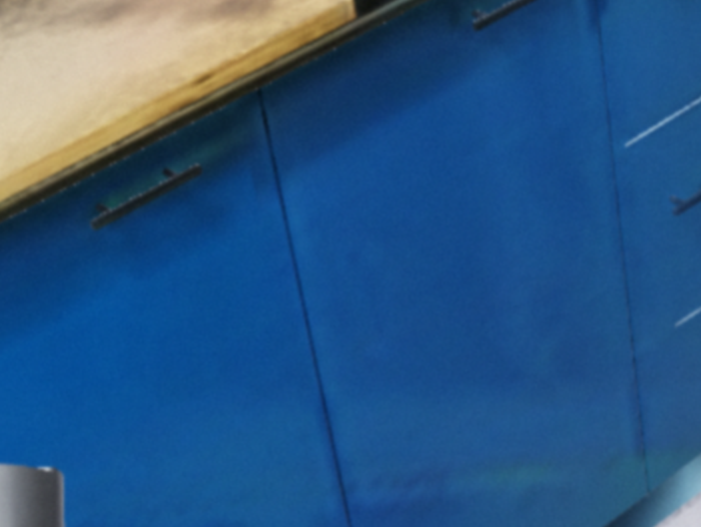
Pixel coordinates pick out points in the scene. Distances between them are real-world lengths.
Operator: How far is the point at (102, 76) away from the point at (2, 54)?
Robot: About 0.12 m apart.
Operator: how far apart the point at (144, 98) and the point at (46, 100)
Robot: approx 0.08 m
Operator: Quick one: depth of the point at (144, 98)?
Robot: Approximately 1.31 m.
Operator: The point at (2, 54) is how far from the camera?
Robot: That's 1.43 m.
